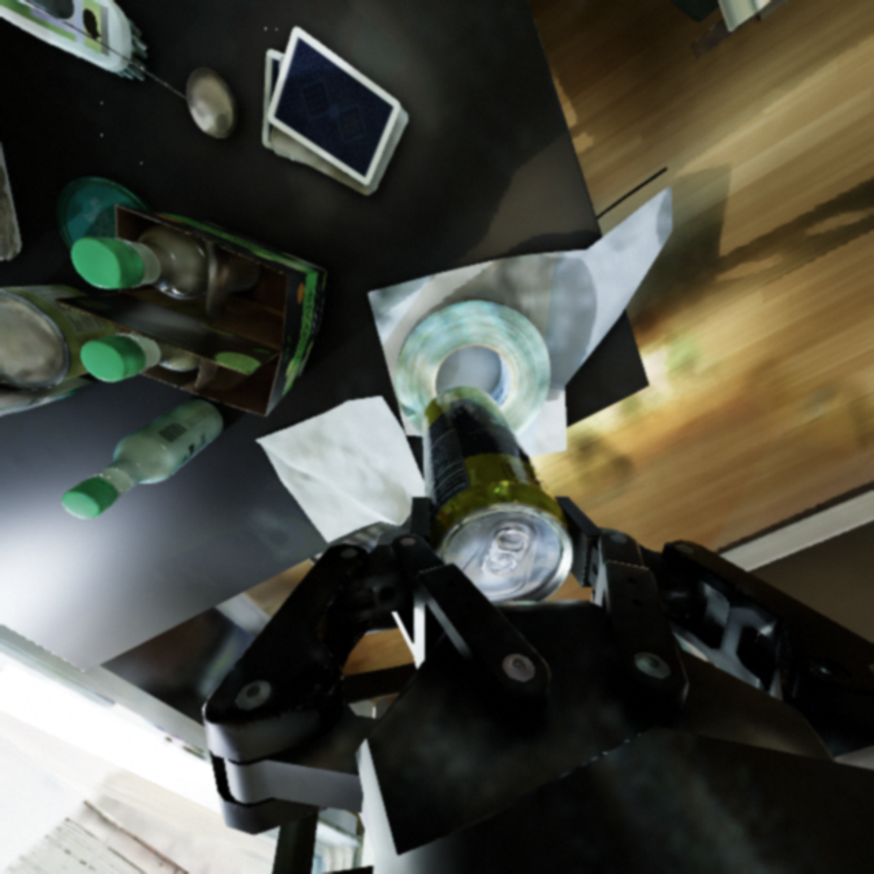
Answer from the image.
### Do you know how far the fingertips are from the cardboard bottle box near (266, 321), in centimeters? No need to be exact. Just the number.
27

### Please tell me the depth of the white paper napkin near (358, 440) as seen from the camera. Use centimeters. No need to be exact. Just the number.
43

### Does the white paper napkin near (358, 440) lie left or right of the jaws?
left

